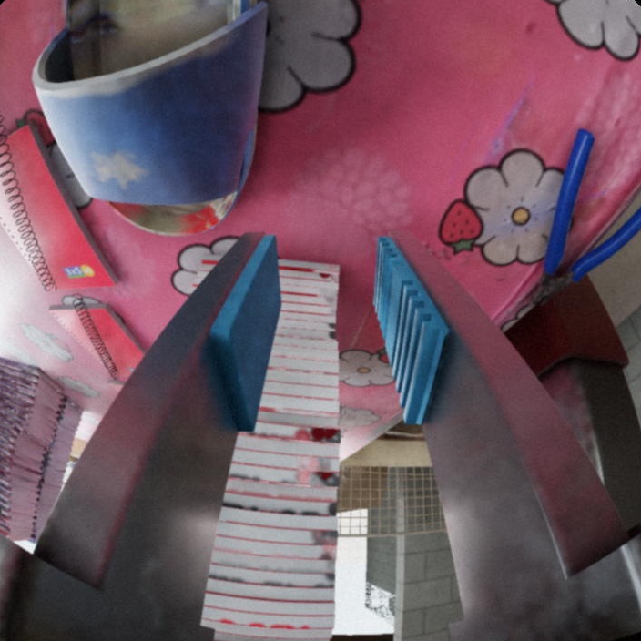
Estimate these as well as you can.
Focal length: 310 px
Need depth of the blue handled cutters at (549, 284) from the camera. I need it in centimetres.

16.8 centimetres.

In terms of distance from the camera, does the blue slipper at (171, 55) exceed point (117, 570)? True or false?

True.

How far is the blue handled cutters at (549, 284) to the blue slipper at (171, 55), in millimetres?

224 millimetres.

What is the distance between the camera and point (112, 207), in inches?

4.9 inches.

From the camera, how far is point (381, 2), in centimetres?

6.9 centimetres.

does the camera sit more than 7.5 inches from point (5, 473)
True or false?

True.

